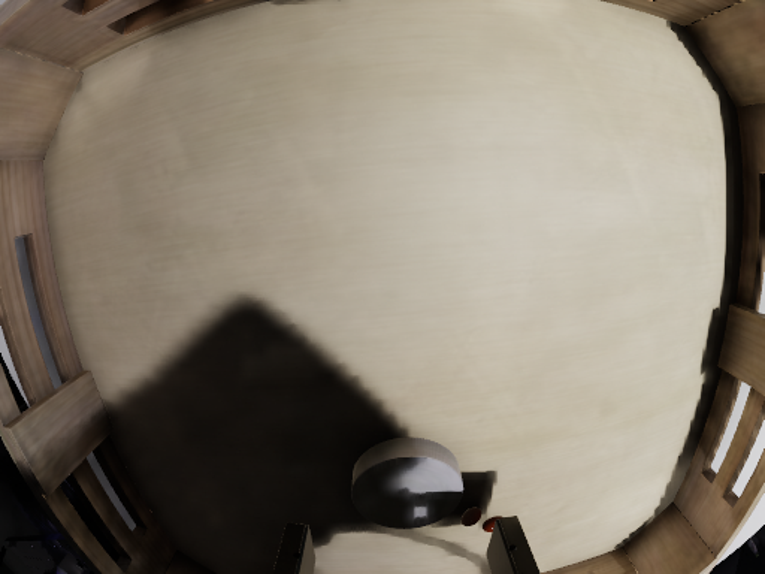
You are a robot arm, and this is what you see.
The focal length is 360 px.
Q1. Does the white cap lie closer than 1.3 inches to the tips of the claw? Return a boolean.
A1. True

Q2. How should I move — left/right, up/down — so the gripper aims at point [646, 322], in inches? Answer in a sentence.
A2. The sideways and vertical offset from the gripper's axis to point [646, 322] is 3.5 inches right and 2.6 inches up.

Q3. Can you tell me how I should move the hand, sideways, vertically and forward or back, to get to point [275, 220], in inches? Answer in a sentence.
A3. The fingertips will meet point [275, 220] after a gripper-frame move of 1.5 inches left, 3.9 inches up and 0.8 inches forward.

